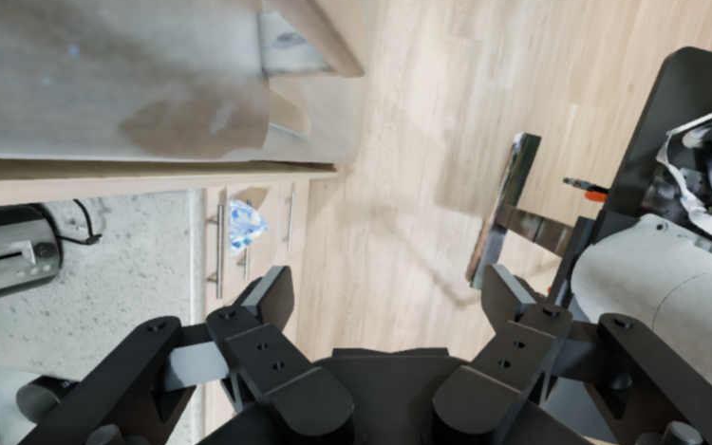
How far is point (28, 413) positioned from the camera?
732 mm

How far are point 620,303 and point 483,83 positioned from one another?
113.2 centimetres

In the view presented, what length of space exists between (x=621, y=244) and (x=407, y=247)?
3.403 ft

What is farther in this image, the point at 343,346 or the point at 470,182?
the point at 343,346

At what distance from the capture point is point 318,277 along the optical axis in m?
1.513

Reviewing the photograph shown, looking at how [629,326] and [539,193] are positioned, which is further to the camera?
[539,193]

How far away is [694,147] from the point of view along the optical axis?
0.394 metres

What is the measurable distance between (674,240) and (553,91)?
3.616 feet

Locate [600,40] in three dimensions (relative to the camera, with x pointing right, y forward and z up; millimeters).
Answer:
(899, 1190, 657)

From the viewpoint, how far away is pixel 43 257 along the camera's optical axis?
2.024ft

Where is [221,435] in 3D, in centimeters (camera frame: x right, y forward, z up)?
(-2.5, 6.2, -4.1)

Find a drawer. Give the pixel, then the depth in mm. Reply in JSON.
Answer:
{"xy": [296, 199], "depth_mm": 1221}

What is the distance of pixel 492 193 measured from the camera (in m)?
1.329

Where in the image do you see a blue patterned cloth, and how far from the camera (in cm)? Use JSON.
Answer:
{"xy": [241, 217], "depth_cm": 80.5}

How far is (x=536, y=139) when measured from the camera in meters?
1.183

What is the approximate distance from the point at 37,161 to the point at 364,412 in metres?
0.503

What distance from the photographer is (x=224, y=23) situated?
7.08 inches

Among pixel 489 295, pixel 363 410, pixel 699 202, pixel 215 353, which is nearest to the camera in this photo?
pixel 363 410

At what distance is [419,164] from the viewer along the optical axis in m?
1.364
